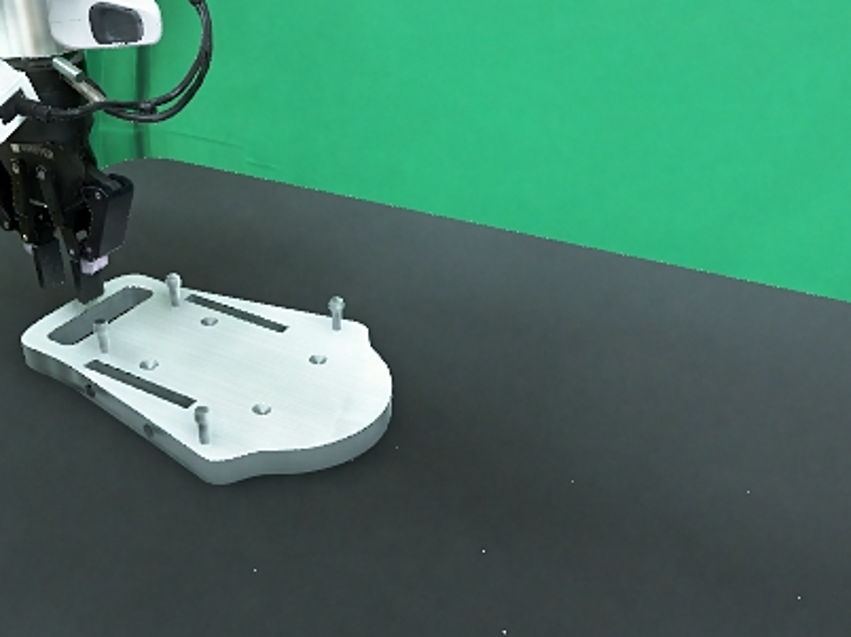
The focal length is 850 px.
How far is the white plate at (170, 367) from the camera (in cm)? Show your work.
Real span ≈ 27.4 cm
Edge pixels: (25, 354), (391, 407)
Span in pixels = √((391 − 25)² + (407 − 354)²) = 370 px
Depth = focal length × real span ÷ span in pixels = 850 × 27.4 ÷ 370 = 62.9 cm
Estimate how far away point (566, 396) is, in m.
0.619
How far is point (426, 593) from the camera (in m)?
0.470
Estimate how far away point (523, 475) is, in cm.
55.0
